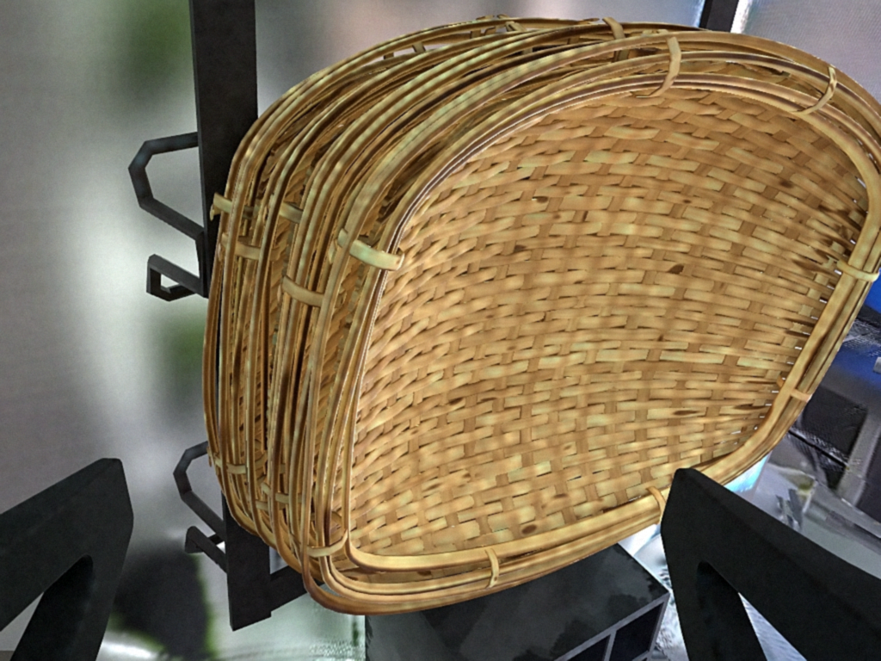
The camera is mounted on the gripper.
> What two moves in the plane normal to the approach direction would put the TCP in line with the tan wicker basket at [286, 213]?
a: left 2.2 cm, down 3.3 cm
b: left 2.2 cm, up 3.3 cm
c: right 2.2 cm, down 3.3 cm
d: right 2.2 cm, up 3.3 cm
b: left 2.2 cm, up 3.3 cm
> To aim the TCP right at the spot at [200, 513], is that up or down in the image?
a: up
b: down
b: down
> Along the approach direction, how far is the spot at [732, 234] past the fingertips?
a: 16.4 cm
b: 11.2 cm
b: 11.2 cm
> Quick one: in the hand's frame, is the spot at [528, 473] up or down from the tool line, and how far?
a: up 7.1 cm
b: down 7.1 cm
b: down 7.1 cm
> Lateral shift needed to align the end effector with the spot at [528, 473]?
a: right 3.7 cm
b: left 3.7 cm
a: right 3.7 cm
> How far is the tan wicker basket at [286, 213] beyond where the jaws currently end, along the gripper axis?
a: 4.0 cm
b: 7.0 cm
a: 4.0 cm
